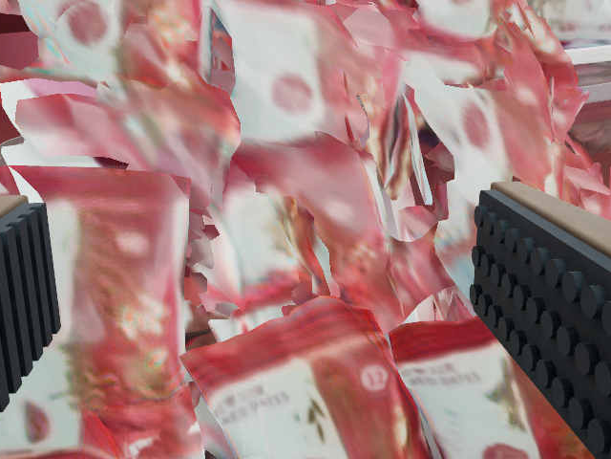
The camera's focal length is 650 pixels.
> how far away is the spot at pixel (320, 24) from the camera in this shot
17.3 cm
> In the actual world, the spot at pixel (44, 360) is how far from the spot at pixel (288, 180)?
6.9 cm
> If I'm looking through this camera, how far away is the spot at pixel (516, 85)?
17.7 cm
